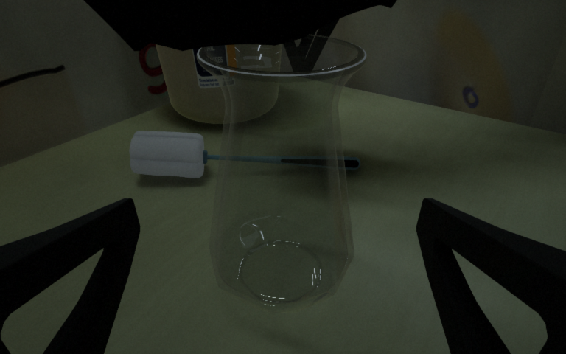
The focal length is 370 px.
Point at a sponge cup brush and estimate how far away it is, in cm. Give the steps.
Pixel: (166, 155)
Edge pixels: (172, 176), (175, 132)
Size in pixels = √((175 - 172)² + (176 - 132)²) = 44 px
Real size ≈ 4.8 cm
Distance = focal length × real size / size in pixels = 370 × 4.8 / 44 = 40.4 cm
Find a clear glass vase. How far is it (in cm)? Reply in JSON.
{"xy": [274, 269], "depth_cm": 22.0}
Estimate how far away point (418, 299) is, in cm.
27.5
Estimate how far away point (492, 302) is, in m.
0.273
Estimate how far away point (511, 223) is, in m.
0.351
